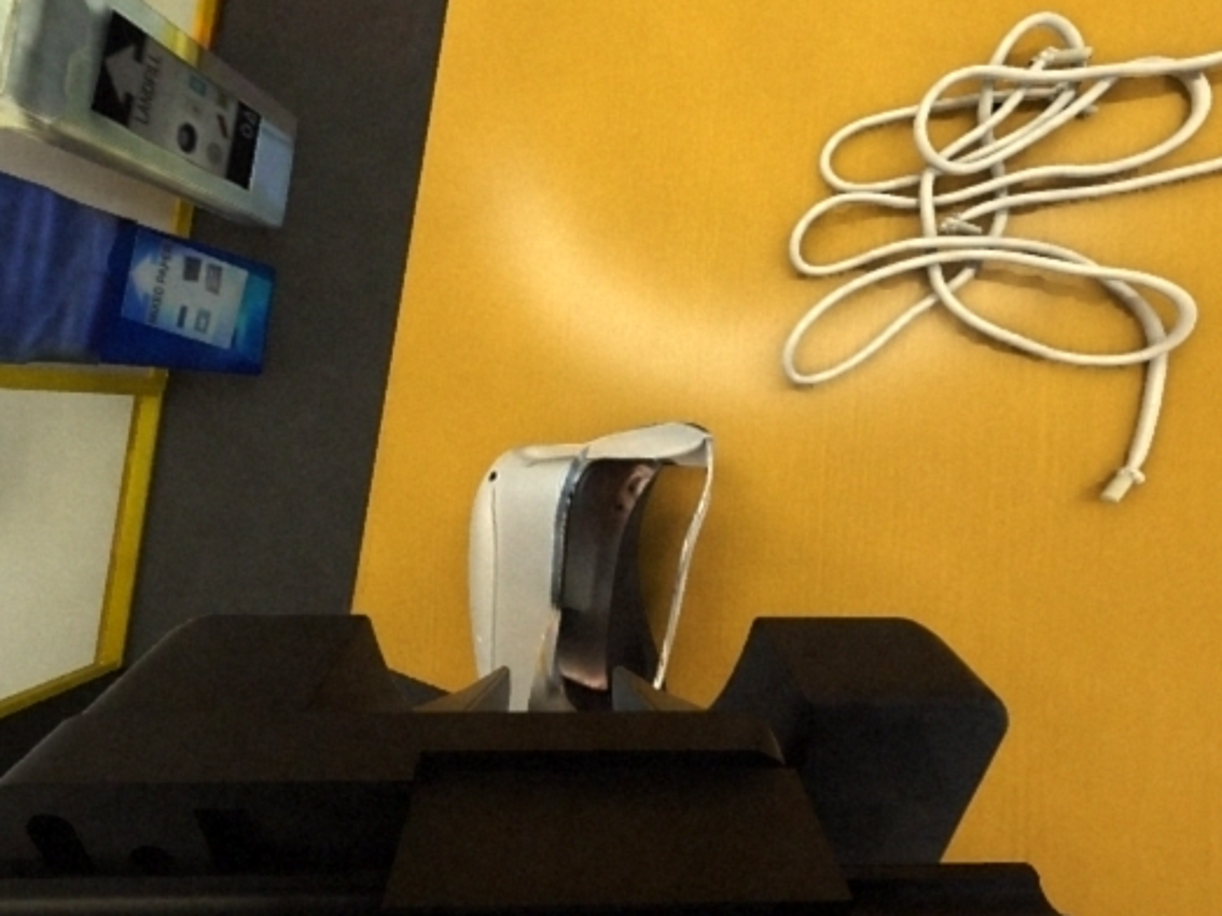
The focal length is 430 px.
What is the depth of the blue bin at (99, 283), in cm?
111.0
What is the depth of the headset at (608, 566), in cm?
24.3
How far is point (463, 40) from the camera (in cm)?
38.1
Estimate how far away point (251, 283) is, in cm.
161.6
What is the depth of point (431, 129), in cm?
38.8
